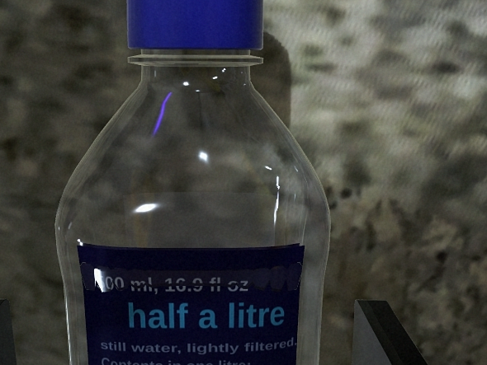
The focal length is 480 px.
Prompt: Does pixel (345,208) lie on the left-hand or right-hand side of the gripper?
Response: Right.

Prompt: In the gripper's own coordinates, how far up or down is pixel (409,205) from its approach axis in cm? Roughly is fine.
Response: 2 centimeters up.

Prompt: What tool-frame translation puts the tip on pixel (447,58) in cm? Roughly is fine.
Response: 8 centimeters right; 7 centimeters up; 3 centimeters forward.

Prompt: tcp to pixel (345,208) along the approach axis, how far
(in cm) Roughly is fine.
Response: 3 centimeters.

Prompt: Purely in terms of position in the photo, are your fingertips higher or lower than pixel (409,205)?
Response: Lower.

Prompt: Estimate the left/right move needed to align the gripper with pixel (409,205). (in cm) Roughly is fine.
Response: 7 centimeters right.

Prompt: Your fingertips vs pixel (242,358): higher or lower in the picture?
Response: Higher.

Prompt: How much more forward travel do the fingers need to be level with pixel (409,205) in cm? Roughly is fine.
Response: 3 centimeters.

